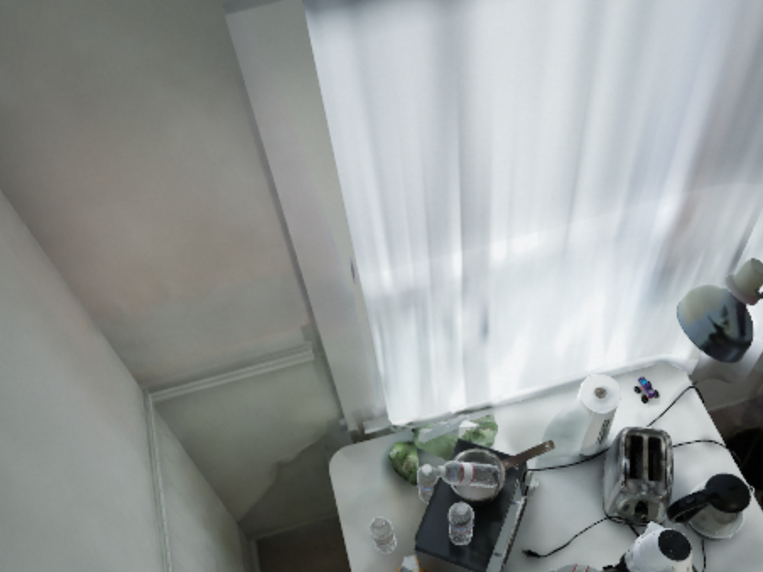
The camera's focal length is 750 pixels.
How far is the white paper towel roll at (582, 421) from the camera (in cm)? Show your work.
Actual size ~ 15.5 cm
Edges: (557, 413), (609, 430)
Size in pixels = sqrt((609 - 557)**2 + (430 - 413)**2) = 55 px
Depth = focal length * actual size / size in pixels = 750 * 15.5 / 55 = 211.4 cm
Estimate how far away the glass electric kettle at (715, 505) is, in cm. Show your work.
Actual size ~ 16.1 cm
Edges: (690, 493), (744, 519)
Size in pixels = sqrt((744 - 690)**2 + (519 - 493)**2) = 60 px
Depth = focal length * actual size / size in pixels = 750 * 16.1 / 60 = 201.3 cm
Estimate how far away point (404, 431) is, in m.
2.447
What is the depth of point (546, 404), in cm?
243.7
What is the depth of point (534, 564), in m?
2.178
